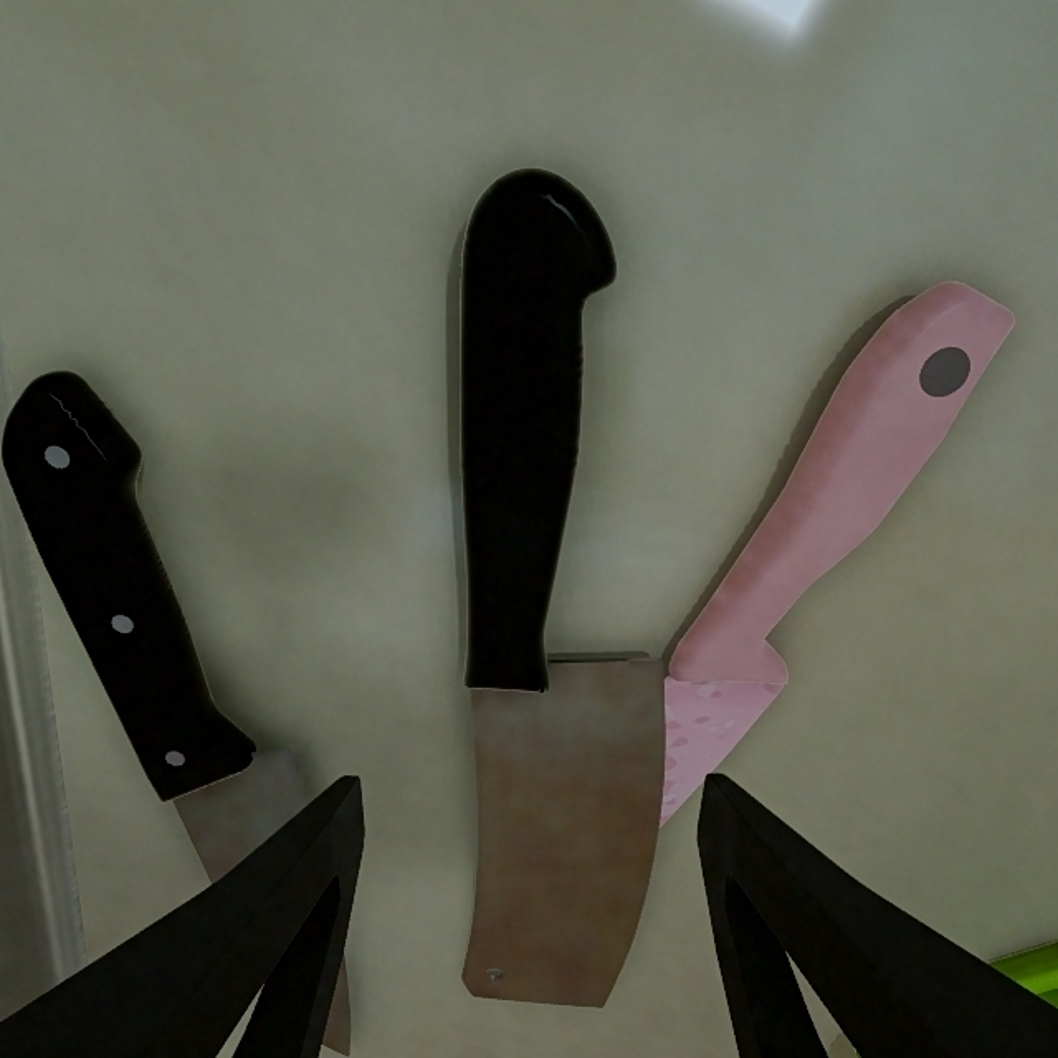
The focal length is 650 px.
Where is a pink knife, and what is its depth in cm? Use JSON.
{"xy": [906, 356], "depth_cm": 14.4}
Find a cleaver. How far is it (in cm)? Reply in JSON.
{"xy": [599, 789], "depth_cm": 21.1}
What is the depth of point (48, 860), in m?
0.230
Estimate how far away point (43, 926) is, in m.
0.244
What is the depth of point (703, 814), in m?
0.106
